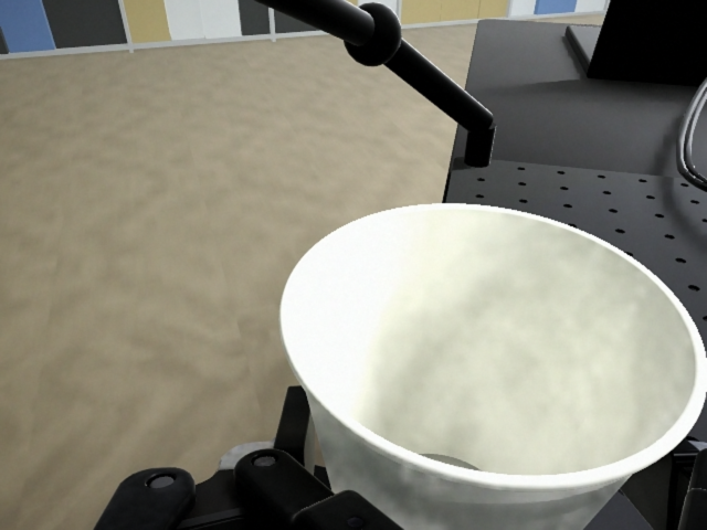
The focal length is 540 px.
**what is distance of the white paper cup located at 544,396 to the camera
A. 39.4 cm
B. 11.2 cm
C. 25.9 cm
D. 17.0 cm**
D

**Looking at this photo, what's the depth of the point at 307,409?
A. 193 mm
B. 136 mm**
B

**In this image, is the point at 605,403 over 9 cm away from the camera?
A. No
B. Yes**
B

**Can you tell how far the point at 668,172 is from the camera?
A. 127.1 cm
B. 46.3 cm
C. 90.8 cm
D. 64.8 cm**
B

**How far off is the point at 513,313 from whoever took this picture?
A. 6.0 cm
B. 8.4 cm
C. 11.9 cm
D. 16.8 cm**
D

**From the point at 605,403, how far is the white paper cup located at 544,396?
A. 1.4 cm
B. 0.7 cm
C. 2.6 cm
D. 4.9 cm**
C

